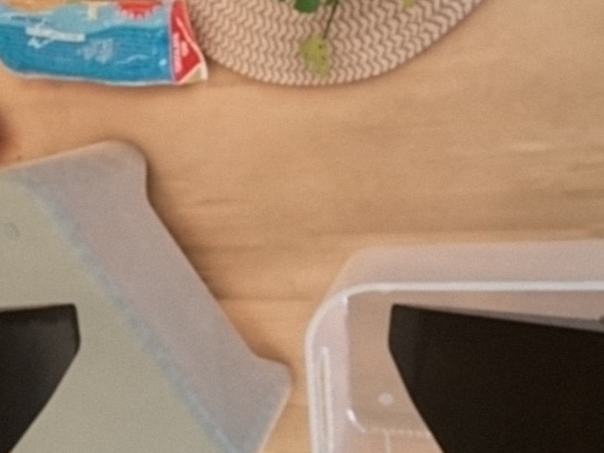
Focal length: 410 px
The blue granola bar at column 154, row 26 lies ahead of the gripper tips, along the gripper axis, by 14.1 cm.
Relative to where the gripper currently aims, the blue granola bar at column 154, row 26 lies 4.4 cm to the left and 8.4 cm up.
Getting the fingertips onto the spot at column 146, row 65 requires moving 4.9 cm to the left, 6.7 cm up and 14.3 cm forward.
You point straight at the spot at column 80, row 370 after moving 7.5 cm to the left and 6.8 cm down.
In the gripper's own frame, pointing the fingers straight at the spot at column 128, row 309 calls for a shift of 5.0 cm to the left and 3.6 cm down.
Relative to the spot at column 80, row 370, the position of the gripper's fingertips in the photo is higher.
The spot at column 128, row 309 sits 10.4 cm from the gripper's fingertips.
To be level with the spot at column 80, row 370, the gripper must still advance 8.8 cm.
